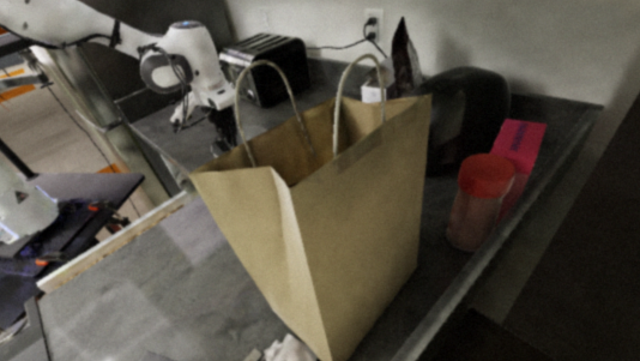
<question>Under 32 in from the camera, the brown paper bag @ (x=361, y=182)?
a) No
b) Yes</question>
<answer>b)</answer>
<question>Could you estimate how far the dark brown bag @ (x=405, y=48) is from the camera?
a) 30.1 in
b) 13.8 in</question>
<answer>a)</answer>
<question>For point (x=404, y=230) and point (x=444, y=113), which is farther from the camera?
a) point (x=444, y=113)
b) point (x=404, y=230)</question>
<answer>a)</answer>
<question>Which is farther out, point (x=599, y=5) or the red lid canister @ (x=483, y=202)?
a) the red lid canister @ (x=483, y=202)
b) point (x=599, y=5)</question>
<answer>b)</answer>
